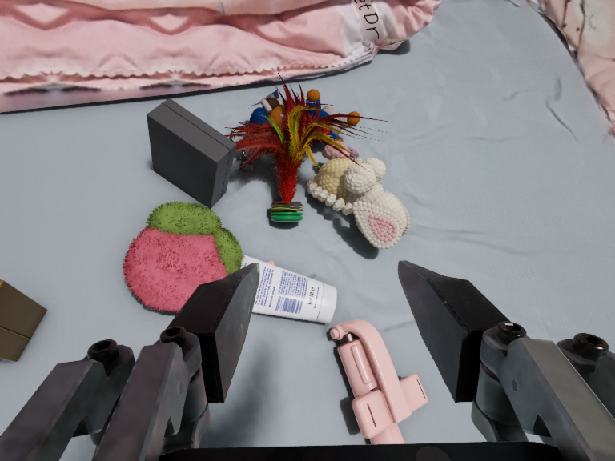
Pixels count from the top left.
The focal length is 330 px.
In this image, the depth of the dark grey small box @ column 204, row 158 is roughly 0.274 meters.
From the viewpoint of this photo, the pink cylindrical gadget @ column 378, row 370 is 0.282 meters away.
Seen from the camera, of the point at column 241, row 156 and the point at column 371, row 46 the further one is the point at column 371, row 46.
